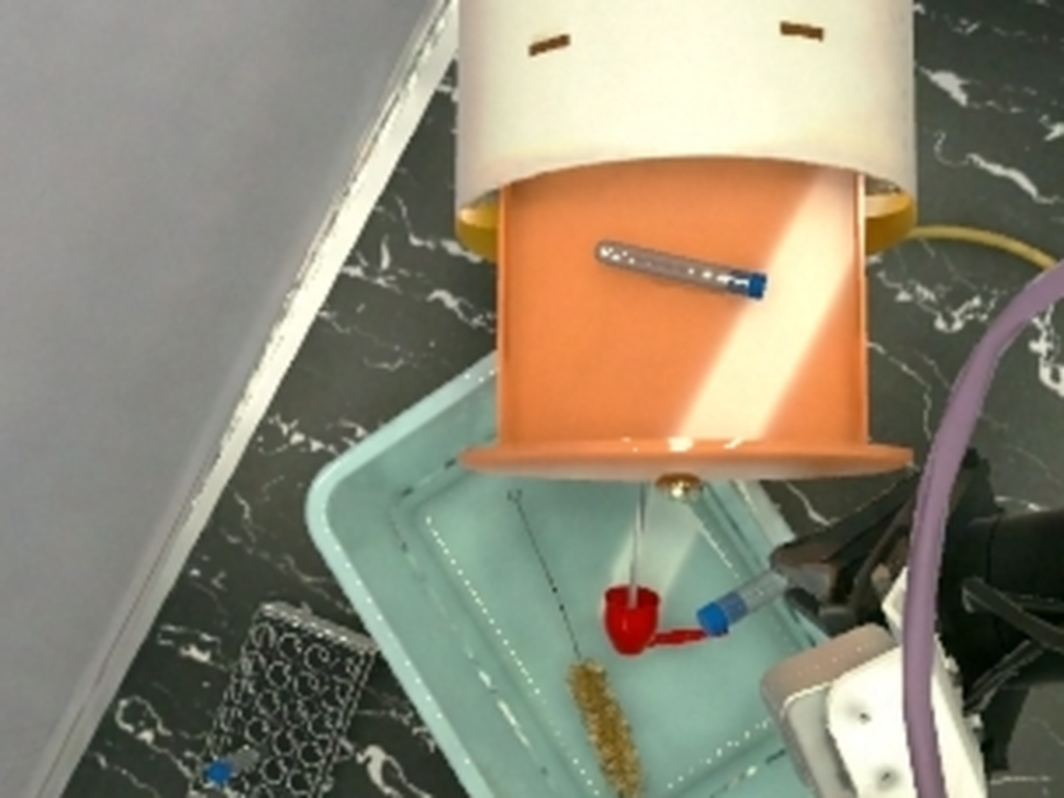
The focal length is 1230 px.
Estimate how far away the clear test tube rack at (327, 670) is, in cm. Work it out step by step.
Physical size ≈ 7.9 cm
Edge pixels: (224, 698), (339, 743)
Apparent size = √((339 - 224)² + (743 - 698)²) = 123 px
Depth = focal length × physical size / apparent size = 1230 × 7.9 / 123 = 79.0 cm
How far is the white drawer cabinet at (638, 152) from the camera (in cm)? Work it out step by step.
Physical size ≈ 22.4 cm
Edge pixels: (458, 152), (917, 152)
Apparent size = 917 - 458 = 459 px
Depth = focal length × physical size / apparent size = 1230 × 22.4 / 459 = 60.0 cm
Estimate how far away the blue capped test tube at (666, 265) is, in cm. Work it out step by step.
Physical size ≈ 7.6 cm
Edge pixels: (595, 249), (748, 284)
Apparent size = √((748 - 595)² + (284 - 249)²) = 157 px
Depth = focal length × physical size / apparent size = 1230 × 7.6 / 157 = 59.5 cm
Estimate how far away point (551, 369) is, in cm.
61.1
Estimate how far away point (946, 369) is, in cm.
76.7
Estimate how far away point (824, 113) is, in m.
0.555
